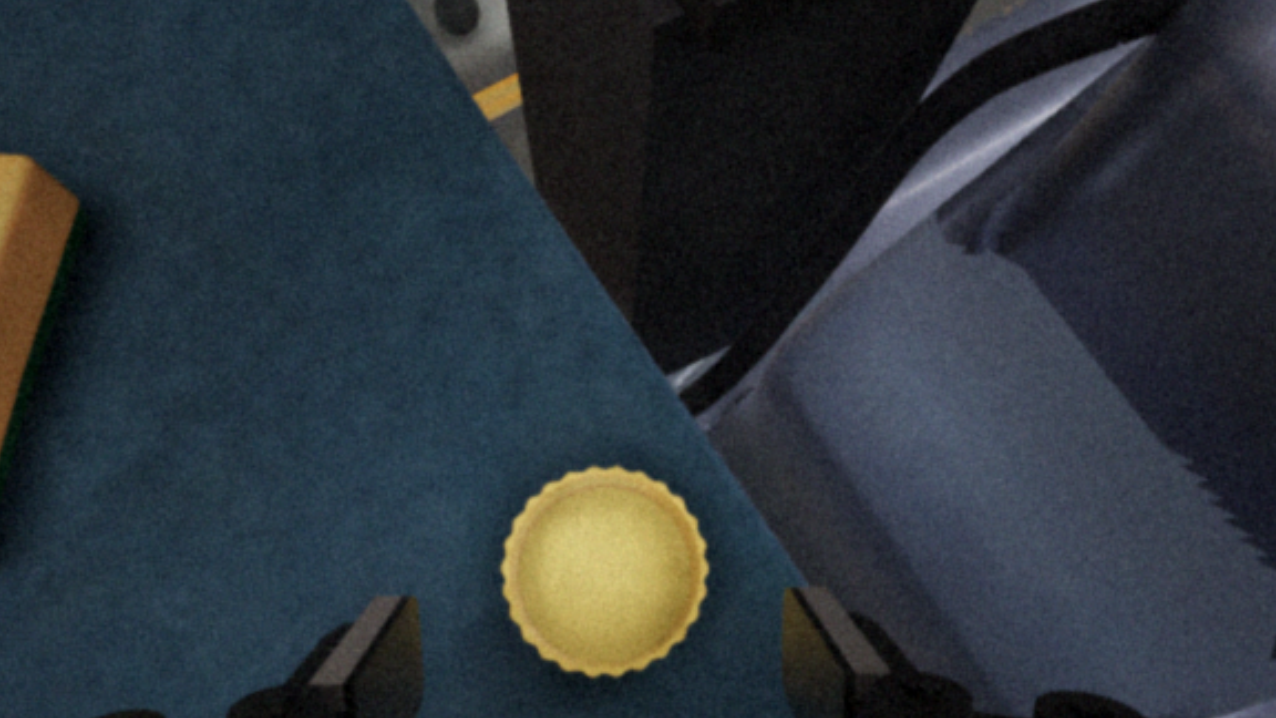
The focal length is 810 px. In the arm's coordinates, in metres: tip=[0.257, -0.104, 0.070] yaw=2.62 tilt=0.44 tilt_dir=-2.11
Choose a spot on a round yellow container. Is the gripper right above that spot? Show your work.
Round yellow container: at (588, 548)
Going straight down, the gripper lands at: (603, 641)
Error right in the image ≈ -0.004 m
Error up in the image ≈ 0.022 m
Image right, in the arm's axes = (cos(yaw), sin(yaw)) = (cos(2.62), sin(2.62)) = (-0.867, 0.498)
Image up, in the arm's axes = (-sin(yaw), cos(yaw)) = (-0.498, -0.867)
Move = error right · image right + error up · image up = -0.004 · (-0.867, 0.498) + 0.022 · (-0.498, -0.867) = (-0.007, -0.021) m
Target = tip + move = (0.257, -0.104) + (-0.007, -0.021) = (0.250, -0.125) m
Distance to move = √((-0.007)² + (-0.021)²) = 0.022 m
Lined up (within 0.02 m)? 0.022 ≥ 0.02, so no
